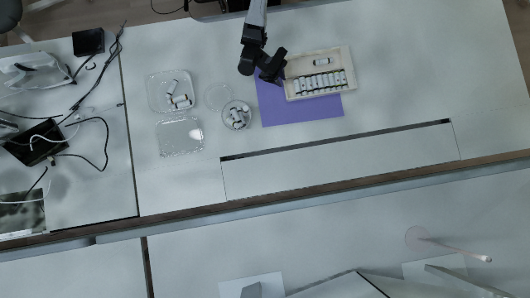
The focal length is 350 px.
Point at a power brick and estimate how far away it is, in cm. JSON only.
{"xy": [87, 37], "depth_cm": 139.1}
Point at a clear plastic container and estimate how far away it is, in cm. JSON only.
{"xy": [180, 133], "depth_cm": 134.5}
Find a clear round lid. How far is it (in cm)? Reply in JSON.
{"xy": [214, 103], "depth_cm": 138.6}
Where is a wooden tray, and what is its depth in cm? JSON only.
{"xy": [340, 61], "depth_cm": 141.6}
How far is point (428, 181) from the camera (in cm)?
95.4
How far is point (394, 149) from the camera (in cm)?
137.2
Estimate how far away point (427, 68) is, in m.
1.420
